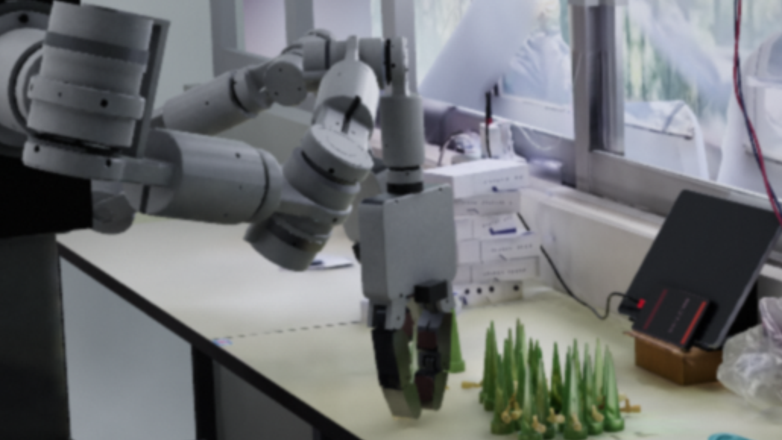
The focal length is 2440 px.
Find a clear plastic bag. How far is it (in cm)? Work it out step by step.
Position in the image: (759, 361)
Opposite edges: (762, 299), (765, 407)
Apparent size = √((765 - 762)² + (407 - 299)²) = 108 px
Real size ≈ 14.1 cm
Depth = focal length · real size / apparent size = 2440 · 14.1 / 108 = 318.6 cm
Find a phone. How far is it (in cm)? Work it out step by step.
Position in the image: (662, 322)
Opposite edges: (662, 341), (683, 289)
Apparent size = √((683 - 662)² + (341 - 289)²) = 56 px
Real size ≈ 7.7 cm
Depth = focal length · real size / apparent size = 2440 · 7.7 / 56 = 335.5 cm
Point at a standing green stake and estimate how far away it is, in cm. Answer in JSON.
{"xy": [573, 419], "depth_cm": 298.1}
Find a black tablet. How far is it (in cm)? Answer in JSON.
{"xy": [691, 240], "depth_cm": 336.5}
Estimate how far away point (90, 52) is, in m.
2.446
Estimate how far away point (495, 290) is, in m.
3.825
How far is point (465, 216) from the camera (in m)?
3.787
